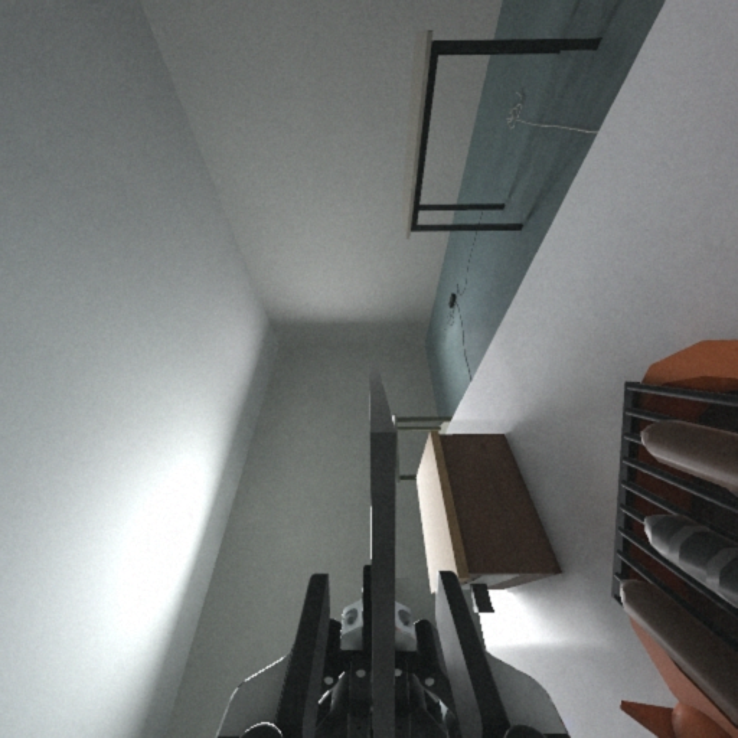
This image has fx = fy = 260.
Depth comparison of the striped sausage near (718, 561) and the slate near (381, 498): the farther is the striped sausage.
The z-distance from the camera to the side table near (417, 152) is 1.329 meters.
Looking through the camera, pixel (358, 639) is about 0.147 meters away.
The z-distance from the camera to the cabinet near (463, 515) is 0.359 meters.
